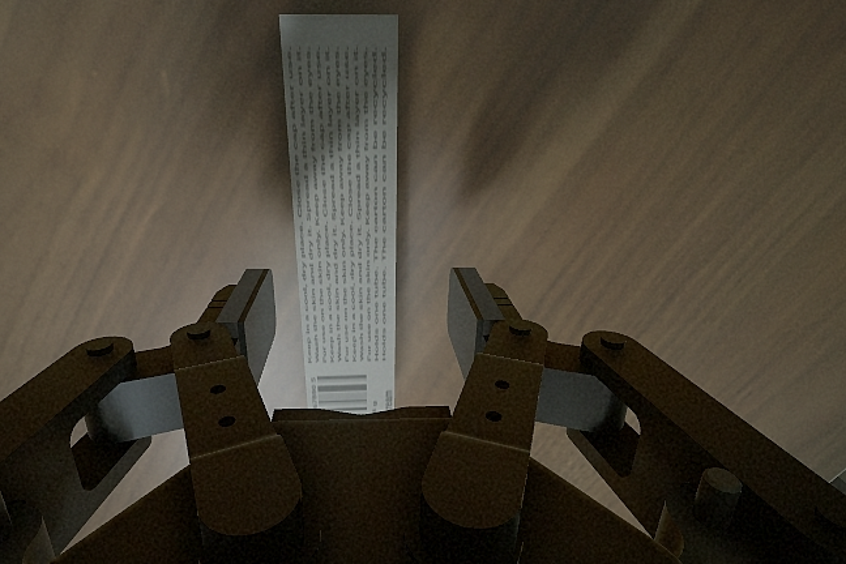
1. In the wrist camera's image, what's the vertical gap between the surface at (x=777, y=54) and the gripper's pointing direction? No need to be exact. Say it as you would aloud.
up by seven centimetres
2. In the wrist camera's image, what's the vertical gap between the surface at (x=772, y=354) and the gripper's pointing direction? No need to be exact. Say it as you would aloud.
down by five centimetres
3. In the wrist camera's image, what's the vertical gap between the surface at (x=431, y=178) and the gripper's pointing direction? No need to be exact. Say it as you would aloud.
up by three centimetres
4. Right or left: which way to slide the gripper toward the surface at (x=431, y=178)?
right
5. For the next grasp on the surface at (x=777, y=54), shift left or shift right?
right
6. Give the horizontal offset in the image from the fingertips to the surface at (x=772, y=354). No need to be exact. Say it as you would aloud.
right by seventeen centimetres
